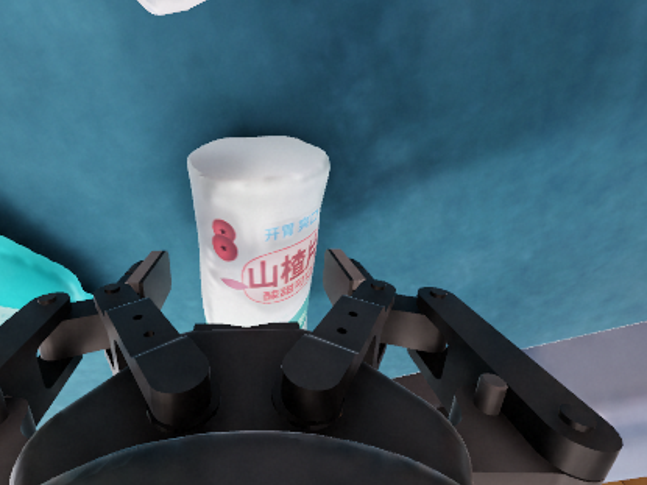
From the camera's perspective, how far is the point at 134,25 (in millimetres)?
106

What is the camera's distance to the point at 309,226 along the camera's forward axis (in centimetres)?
12.4

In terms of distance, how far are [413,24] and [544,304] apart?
0.235 metres

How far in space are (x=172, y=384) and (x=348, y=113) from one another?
13.8cm

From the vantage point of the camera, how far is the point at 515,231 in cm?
22.3

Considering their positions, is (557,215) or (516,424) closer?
(516,424)

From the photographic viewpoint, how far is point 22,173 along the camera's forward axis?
0.402 feet

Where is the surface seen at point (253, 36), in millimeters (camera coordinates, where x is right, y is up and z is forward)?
(-32, 86, 121)

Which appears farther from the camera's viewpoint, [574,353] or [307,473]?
[574,353]

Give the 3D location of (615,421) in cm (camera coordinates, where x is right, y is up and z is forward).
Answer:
(28.3, -18.3, 39.3)

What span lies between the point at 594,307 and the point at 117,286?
341 mm

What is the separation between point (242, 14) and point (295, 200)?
80 millimetres

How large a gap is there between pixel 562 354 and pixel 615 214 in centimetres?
27.9

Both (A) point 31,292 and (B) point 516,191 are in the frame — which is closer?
(A) point 31,292

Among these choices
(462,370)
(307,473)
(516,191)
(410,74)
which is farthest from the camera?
(516,191)

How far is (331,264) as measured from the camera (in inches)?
5.67

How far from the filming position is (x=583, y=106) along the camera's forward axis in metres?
0.180

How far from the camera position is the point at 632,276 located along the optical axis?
0.905 feet

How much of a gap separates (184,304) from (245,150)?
0.431 feet

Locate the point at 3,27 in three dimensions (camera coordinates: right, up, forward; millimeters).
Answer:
(-128, 86, 92)

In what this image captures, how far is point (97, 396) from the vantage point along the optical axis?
0.054 metres

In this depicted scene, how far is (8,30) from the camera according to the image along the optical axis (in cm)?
9.3

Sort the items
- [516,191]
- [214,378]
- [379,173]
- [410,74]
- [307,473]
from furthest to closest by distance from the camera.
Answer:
[516,191], [379,173], [410,74], [214,378], [307,473]
